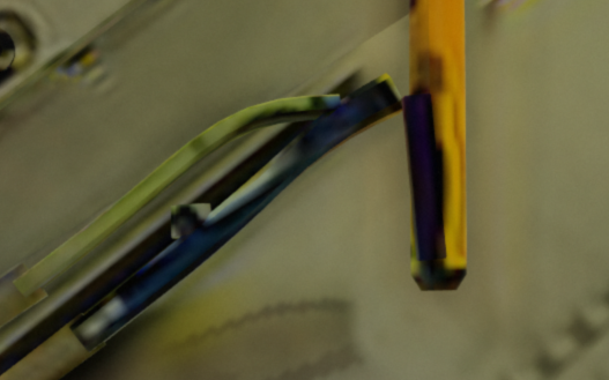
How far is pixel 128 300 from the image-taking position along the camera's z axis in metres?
0.19

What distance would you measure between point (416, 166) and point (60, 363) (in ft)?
0.25

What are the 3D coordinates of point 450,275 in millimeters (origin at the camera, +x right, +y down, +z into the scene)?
(28, 16, 189)

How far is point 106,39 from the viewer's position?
199 millimetres

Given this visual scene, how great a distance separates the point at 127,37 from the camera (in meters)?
0.20

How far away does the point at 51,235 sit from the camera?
19.6 centimetres

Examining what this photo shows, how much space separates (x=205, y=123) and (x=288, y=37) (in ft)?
0.08

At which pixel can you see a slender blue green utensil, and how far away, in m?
(368,99), 0.196 m

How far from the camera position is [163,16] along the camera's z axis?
201 millimetres

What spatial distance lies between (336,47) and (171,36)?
0.03 meters

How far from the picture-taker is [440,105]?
0.19m

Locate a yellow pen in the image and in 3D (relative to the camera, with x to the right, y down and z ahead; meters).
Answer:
[429,211], at (0.024, 0.004, 0.189)

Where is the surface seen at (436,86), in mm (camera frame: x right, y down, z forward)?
(25, -20, 194)

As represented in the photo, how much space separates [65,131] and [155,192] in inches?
0.93

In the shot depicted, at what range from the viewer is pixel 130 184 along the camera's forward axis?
0.20m

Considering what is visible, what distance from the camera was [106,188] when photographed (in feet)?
0.65
